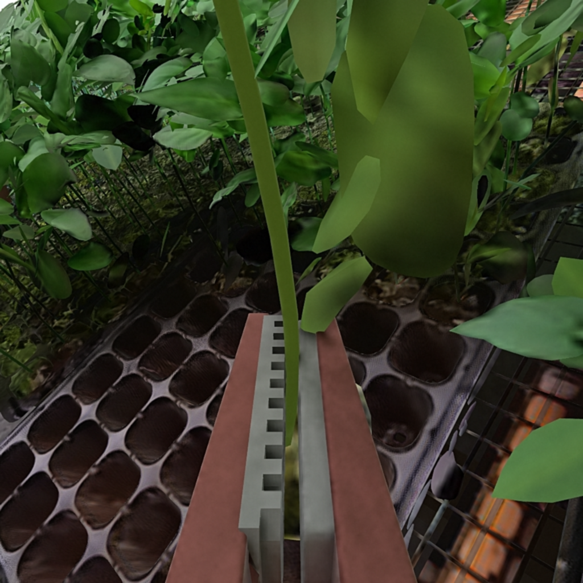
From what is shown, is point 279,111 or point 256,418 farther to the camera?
point 279,111

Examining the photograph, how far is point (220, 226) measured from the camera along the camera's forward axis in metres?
0.376

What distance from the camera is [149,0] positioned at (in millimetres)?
330

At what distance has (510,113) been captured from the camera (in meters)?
0.238

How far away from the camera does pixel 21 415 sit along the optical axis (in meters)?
0.321

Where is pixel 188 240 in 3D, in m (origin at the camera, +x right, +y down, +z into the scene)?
(-0.106, -0.052, 0.415)

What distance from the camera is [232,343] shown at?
1.061ft

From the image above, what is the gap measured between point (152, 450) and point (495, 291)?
0.253 meters

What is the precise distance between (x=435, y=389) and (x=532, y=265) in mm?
105

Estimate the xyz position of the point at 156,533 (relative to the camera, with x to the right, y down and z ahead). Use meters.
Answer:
(-0.084, 0.152, 0.253)

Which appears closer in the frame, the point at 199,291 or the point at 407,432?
the point at 407,432

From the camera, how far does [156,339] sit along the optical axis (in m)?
0.326

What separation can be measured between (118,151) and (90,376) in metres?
0.187

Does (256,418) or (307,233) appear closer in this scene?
(256,418)

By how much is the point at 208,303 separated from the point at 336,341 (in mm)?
293

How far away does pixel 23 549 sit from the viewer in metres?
0.244

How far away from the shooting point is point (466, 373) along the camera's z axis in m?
0.225
